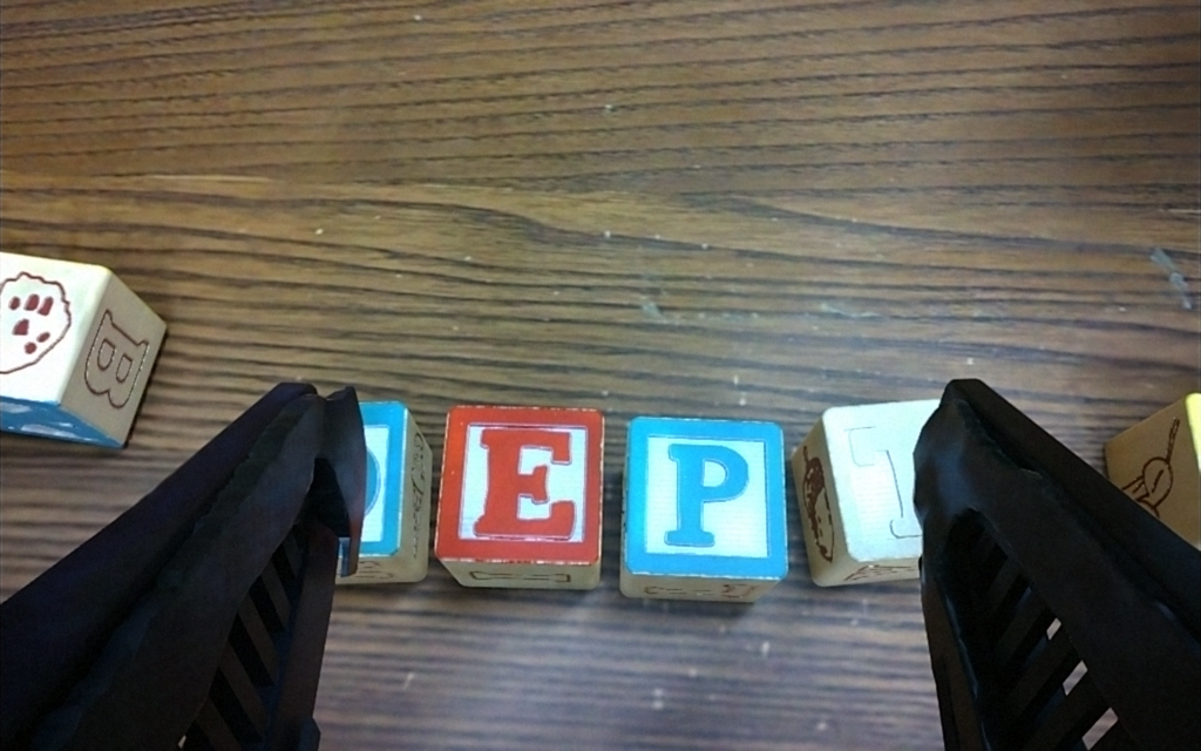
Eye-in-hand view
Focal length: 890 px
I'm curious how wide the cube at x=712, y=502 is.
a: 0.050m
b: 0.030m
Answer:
b: 0.030m
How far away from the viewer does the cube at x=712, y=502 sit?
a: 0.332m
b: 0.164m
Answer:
b: 0.164m
